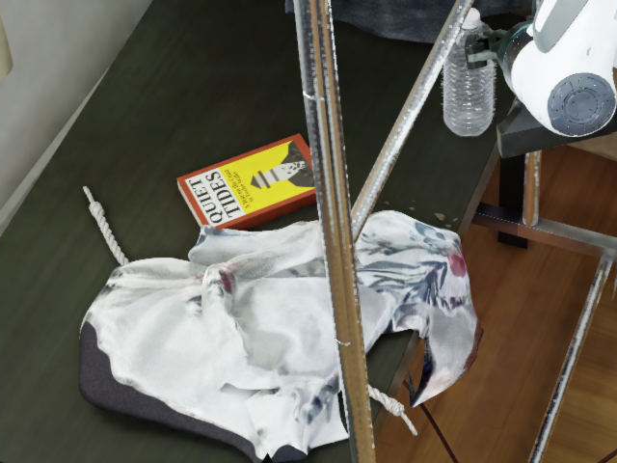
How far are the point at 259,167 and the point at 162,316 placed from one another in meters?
0.298

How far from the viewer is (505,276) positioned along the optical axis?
265.5 cm

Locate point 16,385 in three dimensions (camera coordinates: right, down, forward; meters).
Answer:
(-0.352, 0.186, 2.028)

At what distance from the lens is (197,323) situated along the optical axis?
1987mm

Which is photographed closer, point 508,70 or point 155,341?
point 508,70

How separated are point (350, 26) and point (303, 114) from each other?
180 mm

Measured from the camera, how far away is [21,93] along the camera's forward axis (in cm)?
257.0

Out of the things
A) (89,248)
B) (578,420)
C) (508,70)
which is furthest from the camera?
(578,420)

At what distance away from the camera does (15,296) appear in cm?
211.5

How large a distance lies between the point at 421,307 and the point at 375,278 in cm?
6.7

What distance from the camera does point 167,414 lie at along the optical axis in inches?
76.58

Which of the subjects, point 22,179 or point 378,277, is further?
point 22,179

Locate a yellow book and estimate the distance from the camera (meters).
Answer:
(244, 182), 2.183 meters

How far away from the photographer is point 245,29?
94.31 inches

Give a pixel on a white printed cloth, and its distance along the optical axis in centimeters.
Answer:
(216, 317), 197.3 centimeters

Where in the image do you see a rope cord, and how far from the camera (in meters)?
(97,207), 2.182 meters

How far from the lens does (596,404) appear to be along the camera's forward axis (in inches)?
98.10

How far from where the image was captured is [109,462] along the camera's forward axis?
6.397 feet

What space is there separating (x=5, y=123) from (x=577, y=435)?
3.205ft

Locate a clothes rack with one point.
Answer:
[330,201]

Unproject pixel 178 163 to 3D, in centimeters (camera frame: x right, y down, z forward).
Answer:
(-17.3, -9.1, 224.0)
